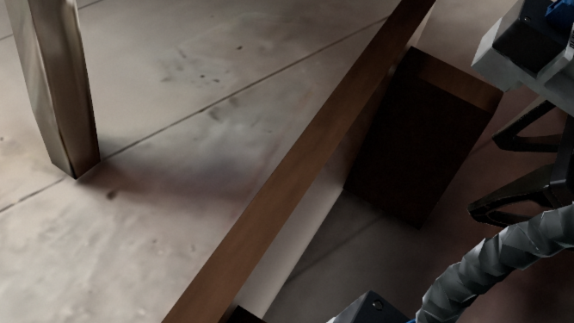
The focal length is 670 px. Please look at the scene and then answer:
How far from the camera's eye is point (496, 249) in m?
0.16

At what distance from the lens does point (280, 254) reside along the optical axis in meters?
0.35

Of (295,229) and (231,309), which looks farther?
(295,229)

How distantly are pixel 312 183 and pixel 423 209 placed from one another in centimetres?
18.7

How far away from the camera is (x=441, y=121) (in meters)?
0.43

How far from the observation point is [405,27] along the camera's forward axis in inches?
16.00

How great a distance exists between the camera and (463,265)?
0.17 m

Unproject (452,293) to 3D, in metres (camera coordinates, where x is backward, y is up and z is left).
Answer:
(-0.167, -0.032, -0.040)

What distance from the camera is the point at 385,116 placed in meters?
0.45

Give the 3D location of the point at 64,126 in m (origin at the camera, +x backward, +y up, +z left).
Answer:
(-0.470, 0.025, 0.159)

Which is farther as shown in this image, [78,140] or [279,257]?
[78,140]

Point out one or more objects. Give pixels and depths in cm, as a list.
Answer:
- wooden chair (56,32): 41.4 cm
- low brown wooden footstool (423,125): 43.6 cm

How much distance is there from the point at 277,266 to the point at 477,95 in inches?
6.40

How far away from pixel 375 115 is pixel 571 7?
0.470 feet

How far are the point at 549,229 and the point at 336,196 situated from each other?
0.34 m

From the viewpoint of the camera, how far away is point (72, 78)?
0.45 meters

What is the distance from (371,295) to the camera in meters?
0.23

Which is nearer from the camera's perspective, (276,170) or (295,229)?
(276,170)
